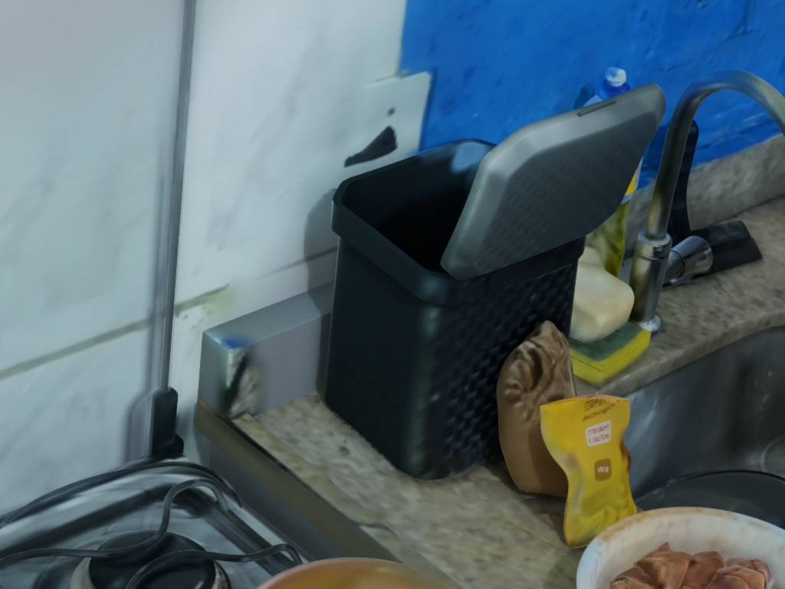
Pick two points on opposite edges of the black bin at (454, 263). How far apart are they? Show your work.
Real size: about 20.9 cm
Edges: (333, 195), (574, 296)
Apparent size = sqrt((574 - 333)^2 + (296 - 195)^2) = 261 px
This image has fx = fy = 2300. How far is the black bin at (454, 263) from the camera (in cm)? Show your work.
Depth = focal length * real size / apparent size = 2300 * 20.9 / 261 = 184.2 cm
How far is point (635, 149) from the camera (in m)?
1.728
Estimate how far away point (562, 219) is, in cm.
174.2
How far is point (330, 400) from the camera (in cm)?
190.6
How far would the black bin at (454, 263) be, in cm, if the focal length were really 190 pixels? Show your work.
Depth = focal length * real size / apparent size = 190 * 20.9 / 261 = 15.2 cm
